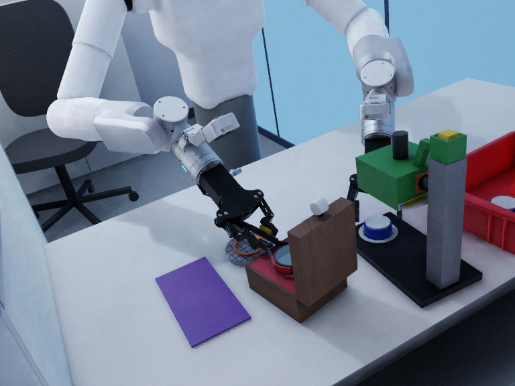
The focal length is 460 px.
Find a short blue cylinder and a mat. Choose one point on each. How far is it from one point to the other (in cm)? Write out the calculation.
Short blue cylinder: at (373, 223), depth ≈ 75.5 cm
Mat: at (202, 302), depth ≈ 71.2 cm
Difference in the image plane ≈ 29.9 cm
Depth difference = 75.5 - 71.2 = 4.3 cm
Distance = sqrt(difference in the image plane^2 + depth difference^2) = sqrt(29.9^2 + 4.3^2) = 30.2 cm
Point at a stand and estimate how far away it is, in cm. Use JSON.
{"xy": [430, 275], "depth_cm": 64.2}
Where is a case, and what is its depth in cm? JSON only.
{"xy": [318, 275], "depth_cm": 59.5}
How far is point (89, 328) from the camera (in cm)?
71.5
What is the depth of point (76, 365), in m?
0.65
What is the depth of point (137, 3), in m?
1.05
